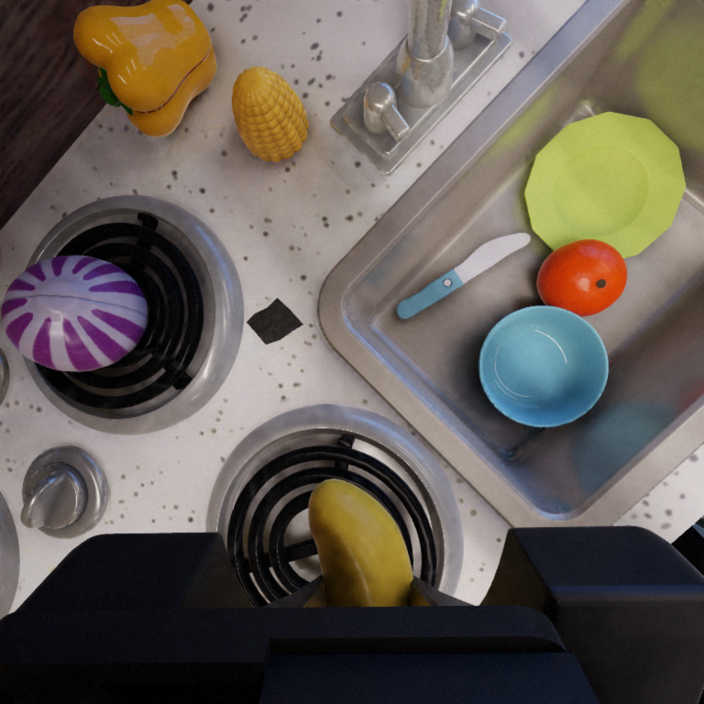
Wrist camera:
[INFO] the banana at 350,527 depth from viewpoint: 5in
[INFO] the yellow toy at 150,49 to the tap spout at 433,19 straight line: 5in
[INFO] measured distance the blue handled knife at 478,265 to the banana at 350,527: 8in
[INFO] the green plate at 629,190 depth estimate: 10in
